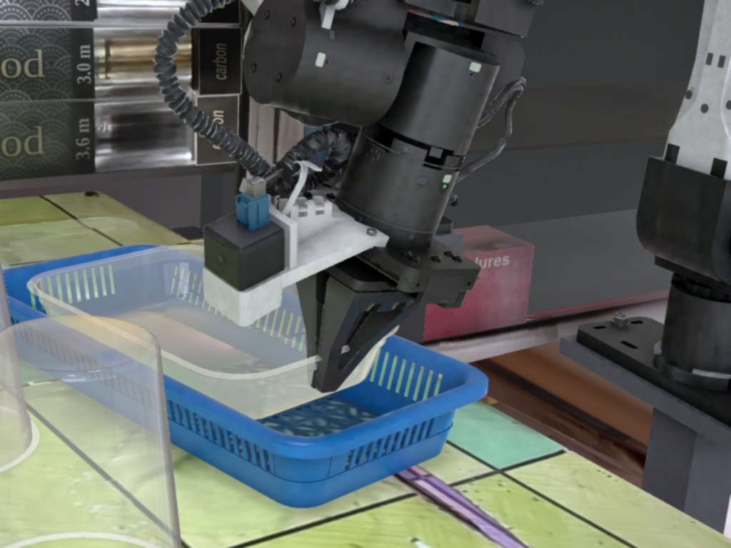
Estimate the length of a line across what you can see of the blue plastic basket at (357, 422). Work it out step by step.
Actual size ~ 16.7 cm
Opposite edges: (183, 450), (480, 399)
Size in the image = sqrt((480 - 183)**2 + (450 - 399)**2) = 301 px
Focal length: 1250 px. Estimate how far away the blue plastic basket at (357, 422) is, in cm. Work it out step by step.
Depth = focal length * actual size / size in the image = 1250 * 16.7 / 301 = 69.4 cm
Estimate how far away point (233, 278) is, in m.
0.60
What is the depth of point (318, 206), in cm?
62.6
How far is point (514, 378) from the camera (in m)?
1.37
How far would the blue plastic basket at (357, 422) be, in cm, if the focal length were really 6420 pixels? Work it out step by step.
Depth = focal length * actual size / size in the image = 6420 * 16.7 / 301 = 356.2 cm
